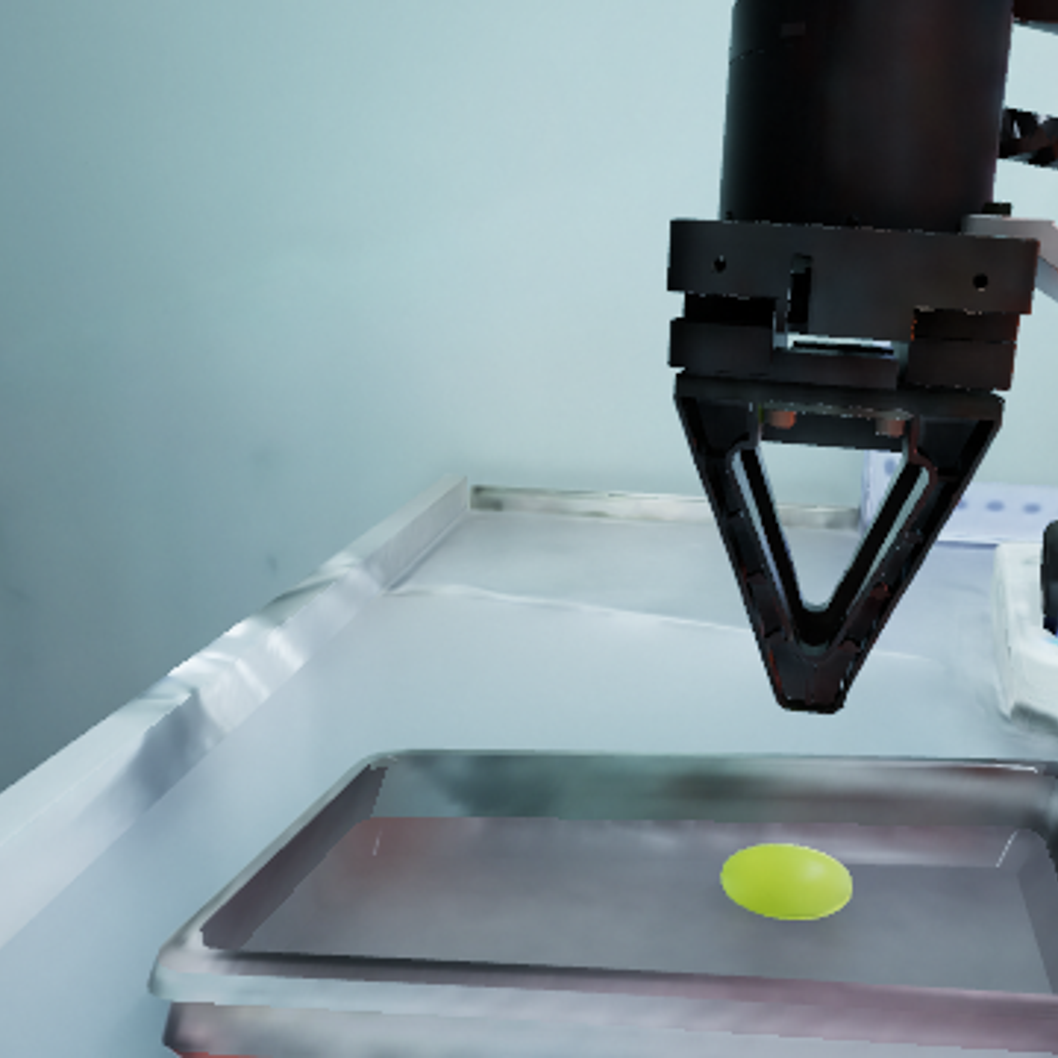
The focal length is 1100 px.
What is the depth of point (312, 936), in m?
0.247
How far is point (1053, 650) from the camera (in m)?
0.417
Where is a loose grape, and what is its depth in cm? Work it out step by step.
Pixel: (806, 880)
Endpoints: (722, 881), (851, 881)
Size in pixels = 851 - 722 = 129 px
Real size ≈ 3.1 cm
Distance = focal length × real size / size in pixels = 1100 × 3.1 / 129 = 26.4 cm
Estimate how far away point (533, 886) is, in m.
0.272
